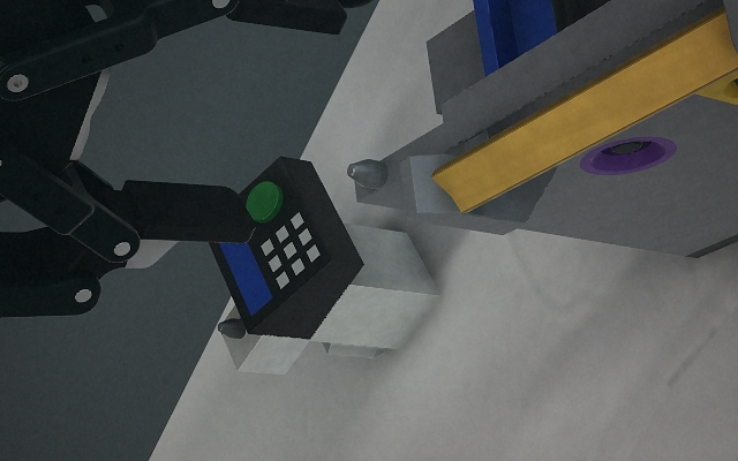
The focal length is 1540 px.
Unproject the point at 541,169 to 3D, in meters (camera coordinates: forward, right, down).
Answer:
(0.321, 0.036, -0.013)

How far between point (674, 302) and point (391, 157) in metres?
0.138

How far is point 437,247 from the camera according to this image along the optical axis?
0.567 metres

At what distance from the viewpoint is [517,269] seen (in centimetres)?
53.2

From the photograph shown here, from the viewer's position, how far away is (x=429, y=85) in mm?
582

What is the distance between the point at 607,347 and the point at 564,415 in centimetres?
2.9

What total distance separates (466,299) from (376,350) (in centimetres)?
4.7

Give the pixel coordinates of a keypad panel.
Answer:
[354, 309]

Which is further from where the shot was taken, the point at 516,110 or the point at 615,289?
the point at 615,289

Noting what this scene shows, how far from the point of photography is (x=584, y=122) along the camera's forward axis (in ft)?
1.014

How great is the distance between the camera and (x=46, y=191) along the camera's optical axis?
1.358ft

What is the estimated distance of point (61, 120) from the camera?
0.409 m

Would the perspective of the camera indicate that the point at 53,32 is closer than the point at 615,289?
Yes

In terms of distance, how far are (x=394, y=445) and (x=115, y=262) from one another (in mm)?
166

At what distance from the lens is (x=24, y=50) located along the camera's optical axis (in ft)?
1.271

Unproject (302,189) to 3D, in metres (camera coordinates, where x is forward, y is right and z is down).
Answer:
(0.545, -0.023, -0.014)

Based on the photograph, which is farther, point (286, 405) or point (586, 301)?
point (286, 405)

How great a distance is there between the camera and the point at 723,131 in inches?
14.64
